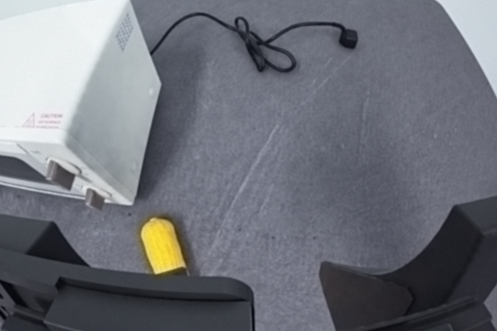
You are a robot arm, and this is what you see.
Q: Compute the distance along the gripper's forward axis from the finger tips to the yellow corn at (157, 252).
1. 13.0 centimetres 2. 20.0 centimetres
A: 1. 13.0 centimetres
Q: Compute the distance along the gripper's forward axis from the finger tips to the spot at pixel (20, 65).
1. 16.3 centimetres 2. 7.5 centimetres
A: 1. 16.3 centimetres
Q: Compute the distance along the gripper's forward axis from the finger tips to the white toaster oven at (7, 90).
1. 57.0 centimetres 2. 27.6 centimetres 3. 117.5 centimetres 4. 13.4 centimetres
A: 4. 13.4 centimetres
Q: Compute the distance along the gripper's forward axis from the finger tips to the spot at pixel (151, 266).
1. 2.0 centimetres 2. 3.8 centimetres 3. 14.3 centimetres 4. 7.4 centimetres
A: 3. 14.3 centimetres
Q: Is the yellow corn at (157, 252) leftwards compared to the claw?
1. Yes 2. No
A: 1. Yes
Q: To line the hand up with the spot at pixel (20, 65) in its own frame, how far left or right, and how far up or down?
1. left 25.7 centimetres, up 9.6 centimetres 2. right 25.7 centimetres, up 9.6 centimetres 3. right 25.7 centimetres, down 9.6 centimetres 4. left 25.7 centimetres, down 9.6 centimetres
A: 1. left 25.7 centimetres, up 9.6 centimetres
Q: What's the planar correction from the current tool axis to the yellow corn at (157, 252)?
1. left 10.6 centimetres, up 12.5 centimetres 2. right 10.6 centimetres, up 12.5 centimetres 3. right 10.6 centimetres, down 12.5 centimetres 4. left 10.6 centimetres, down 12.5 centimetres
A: 4. left 10.6 centimetres, down 12.5 centimetres
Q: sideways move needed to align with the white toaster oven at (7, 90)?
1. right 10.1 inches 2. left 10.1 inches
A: 2. left 10.1 inches
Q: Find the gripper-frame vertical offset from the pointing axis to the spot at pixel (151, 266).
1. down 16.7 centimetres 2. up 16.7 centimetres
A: 1. down 16.7 centimetres
